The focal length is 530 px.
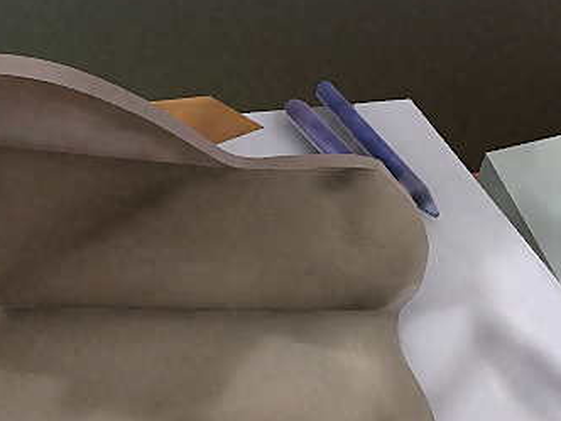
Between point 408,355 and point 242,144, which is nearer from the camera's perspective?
point 408,355

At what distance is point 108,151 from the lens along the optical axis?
13.3cm

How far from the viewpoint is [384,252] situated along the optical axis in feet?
0.52

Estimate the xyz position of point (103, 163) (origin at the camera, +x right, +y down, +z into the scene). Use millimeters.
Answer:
(-46, -12, 141)

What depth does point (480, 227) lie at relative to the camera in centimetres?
21.5

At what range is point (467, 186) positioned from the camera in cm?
23.3

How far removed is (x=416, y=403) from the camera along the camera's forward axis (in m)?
0.15

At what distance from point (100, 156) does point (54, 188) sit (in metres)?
0.02

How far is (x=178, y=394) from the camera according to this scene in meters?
0.15

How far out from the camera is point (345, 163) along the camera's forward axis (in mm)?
132

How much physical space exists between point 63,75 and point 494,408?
14.7 centimetres

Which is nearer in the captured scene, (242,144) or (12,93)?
(12,93)

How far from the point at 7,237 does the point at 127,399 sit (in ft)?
0.19

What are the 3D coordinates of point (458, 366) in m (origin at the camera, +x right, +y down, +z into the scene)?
(0.058, 0.050, 0.167)

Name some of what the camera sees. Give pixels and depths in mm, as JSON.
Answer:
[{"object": "purple handled screwdriver", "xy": [318, 137], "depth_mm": 243}, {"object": "blue pen", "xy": [345, 119], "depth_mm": 255}]

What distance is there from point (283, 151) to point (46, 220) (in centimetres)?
12.1

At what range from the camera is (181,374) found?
15.6 centimetres

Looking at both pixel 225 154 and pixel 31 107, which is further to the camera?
pixel 225 154
